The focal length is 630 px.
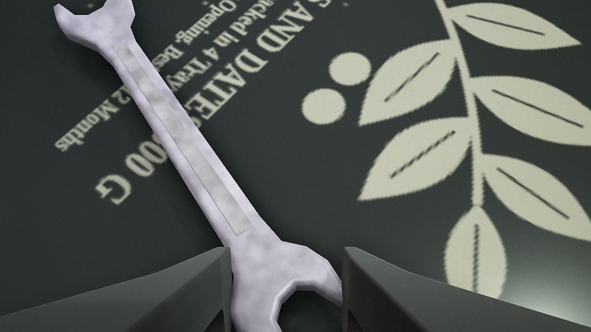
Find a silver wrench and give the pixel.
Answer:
[274, 282]

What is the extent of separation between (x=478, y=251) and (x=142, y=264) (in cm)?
7.8

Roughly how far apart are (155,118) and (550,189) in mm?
99

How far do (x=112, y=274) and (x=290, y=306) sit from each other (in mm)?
42

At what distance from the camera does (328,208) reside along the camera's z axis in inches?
6.05

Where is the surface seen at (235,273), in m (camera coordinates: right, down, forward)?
(-0.013, 0.023, 0.132)

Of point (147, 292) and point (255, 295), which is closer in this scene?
point (147, 292)

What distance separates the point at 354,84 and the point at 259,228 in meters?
0.057

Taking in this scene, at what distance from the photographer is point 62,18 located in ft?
0.565

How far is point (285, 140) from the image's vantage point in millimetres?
164

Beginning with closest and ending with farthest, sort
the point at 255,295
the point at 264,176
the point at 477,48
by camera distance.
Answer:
the point at 255,295 → the point at 264,176 → the point at 477,48

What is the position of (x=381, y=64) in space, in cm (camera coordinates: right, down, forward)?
(2.4, -2.8, 17.7)

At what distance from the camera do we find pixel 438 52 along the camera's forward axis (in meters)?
0.179

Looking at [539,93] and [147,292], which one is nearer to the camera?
[147,292]

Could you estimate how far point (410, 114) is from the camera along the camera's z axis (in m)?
0.168

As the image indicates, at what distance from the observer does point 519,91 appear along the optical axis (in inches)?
6.76

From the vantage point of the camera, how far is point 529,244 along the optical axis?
0.148m

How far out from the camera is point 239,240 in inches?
5.36
